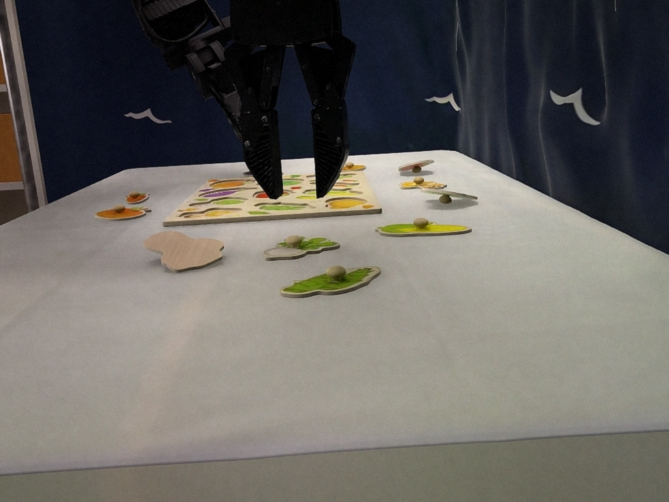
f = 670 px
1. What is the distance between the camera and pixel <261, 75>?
53 centimeters.
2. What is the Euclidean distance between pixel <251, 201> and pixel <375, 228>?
21 centimeters.
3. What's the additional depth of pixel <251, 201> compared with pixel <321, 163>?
23 centimeters.
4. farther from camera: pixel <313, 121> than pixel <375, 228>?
No.
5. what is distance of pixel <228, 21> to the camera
101 centimeters.
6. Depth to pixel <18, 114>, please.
124 centimeters.
